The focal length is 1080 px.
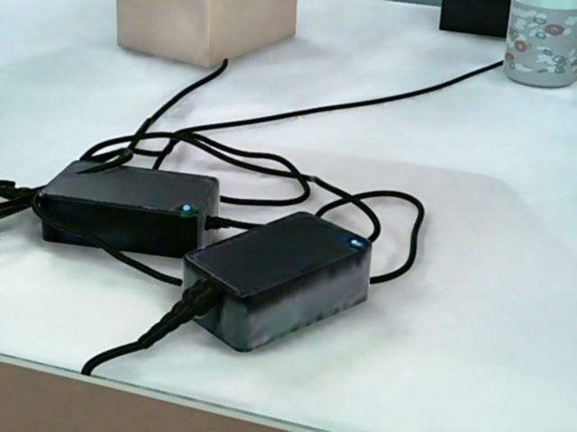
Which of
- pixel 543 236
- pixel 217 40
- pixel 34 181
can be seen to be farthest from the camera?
pixel 217 40

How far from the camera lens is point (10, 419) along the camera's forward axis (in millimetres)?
424

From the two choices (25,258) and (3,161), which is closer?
(25,258)

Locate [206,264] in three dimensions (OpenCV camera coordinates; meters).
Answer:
(-0.038, 0.022, 0.491)

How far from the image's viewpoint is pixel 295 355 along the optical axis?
1.584ft

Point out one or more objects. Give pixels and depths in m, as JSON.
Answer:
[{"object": "black power adapter", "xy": [271, 303], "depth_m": 0.481}]

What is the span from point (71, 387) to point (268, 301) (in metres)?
0.093

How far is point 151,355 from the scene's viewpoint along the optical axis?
477 millimetres

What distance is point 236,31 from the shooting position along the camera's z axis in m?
0.875

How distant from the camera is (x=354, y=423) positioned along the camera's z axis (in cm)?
43.8

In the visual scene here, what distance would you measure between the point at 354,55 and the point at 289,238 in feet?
1.388

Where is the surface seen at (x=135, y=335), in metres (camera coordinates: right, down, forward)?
(-0.070, 0.055, 0.492)

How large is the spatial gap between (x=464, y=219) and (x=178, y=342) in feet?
0.685

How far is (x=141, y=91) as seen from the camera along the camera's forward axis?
802 millimetres

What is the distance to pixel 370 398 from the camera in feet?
1.492

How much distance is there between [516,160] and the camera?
0.707 m

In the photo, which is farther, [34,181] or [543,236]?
[34,181]

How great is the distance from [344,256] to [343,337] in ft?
0.126
